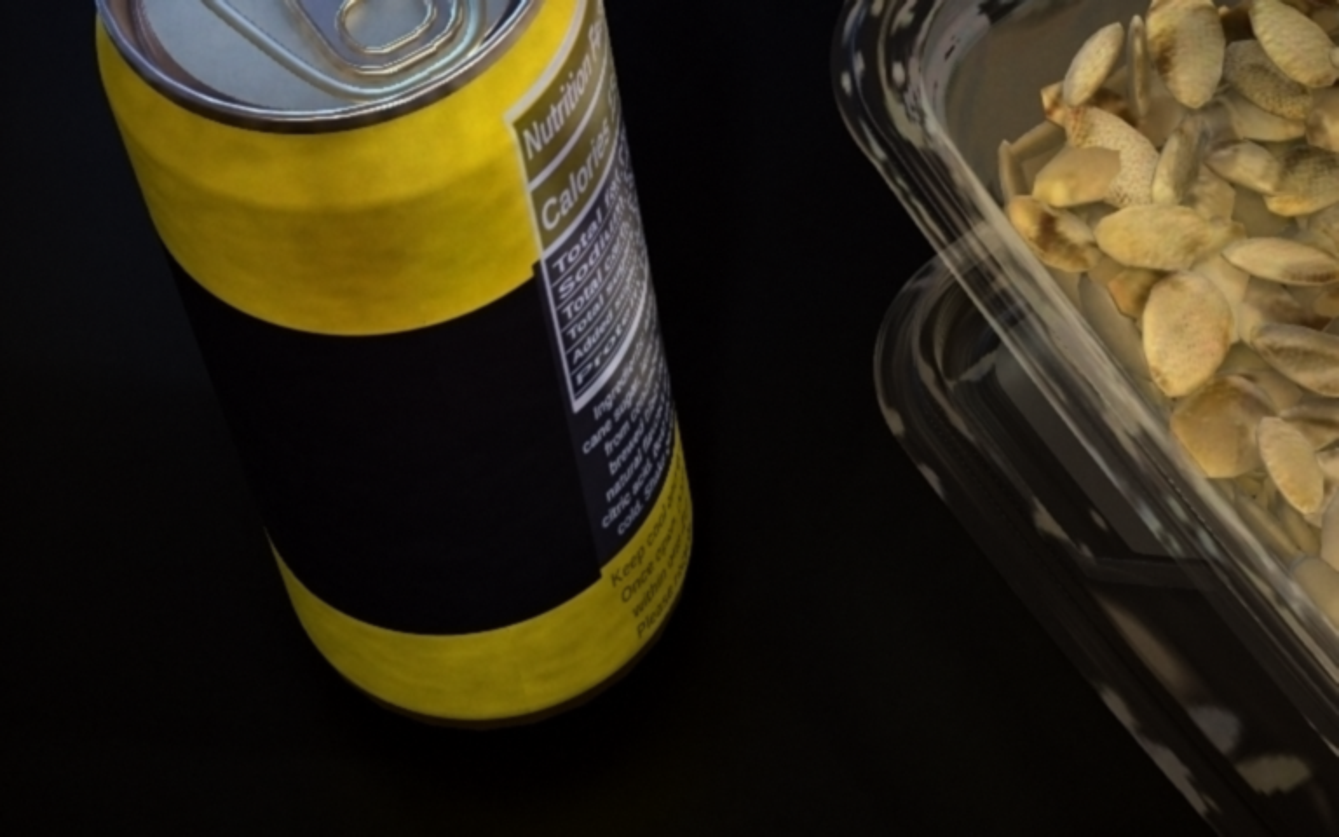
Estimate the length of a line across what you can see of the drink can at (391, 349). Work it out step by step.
Actual span ≈ 5.5 cm
Edges: (211, 382), (655, 303)
Apparent span = sqrt((655 - 211)^2 + (382 - 303)^2) = 451 px
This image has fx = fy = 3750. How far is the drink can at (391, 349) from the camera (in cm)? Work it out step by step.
Distance = focal length * actual span / apparent span = 3750 * 5.5 / 451 = 45.7 cm
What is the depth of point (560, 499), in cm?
46.3
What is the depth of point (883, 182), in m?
0.561
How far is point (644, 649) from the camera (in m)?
0.508
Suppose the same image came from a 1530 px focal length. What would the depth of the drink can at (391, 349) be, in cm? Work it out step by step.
Distance = focal length * actual span / apparent span = 1530 * 5.5 / 451 = 18.7 cm
